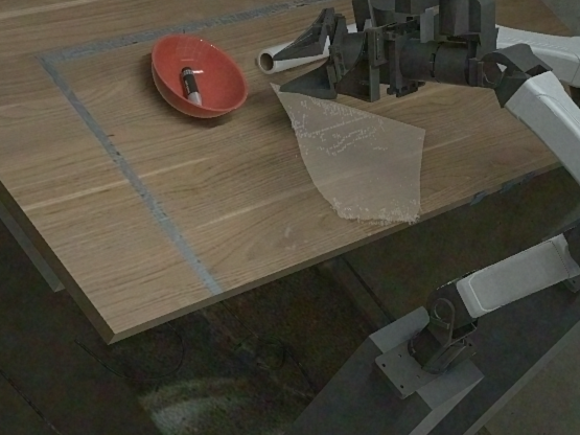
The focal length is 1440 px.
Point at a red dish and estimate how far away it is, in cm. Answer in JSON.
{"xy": [169, 63], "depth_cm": 225.5}
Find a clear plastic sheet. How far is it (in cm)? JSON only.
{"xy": [368, 175], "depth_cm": 231.9}
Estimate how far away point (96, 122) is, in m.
2.113
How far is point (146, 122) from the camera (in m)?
2.163
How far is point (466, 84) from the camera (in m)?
1.911
